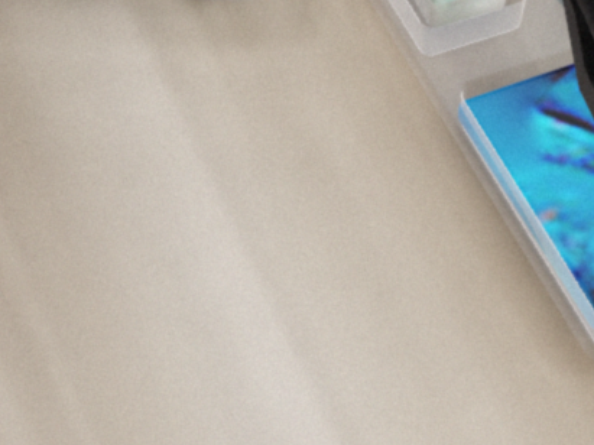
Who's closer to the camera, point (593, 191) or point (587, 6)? Point (587, 6).
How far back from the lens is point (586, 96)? 80.7 cm.
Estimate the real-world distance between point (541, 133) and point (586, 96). 7.1 cm.
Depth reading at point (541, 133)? 87.7 cm.
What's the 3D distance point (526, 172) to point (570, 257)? 2.7 cm.
